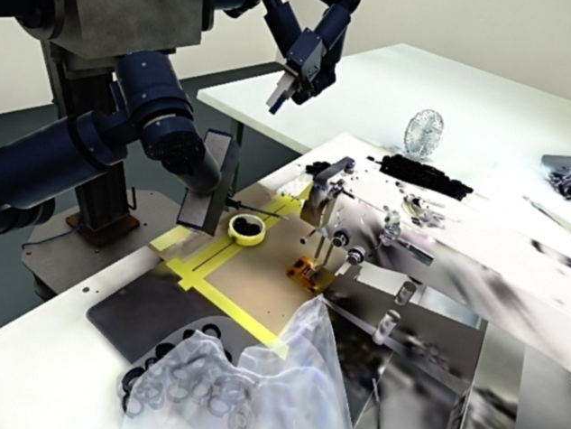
the white machine at (536, 345)/the small white fan at (426, 139) closer to camera	The white machine.
the black screwdriver at (229, 201)/the yellow tape roll at (254, 238) closer to camera	The black screwdriver.
pixel (521, 284)/the dark grey mat at (121, 320) closer to camera	Pixel (521, 284).
pixel (542, 343)/pixel (229, 228) closer to camera	Pixel (542, 343).
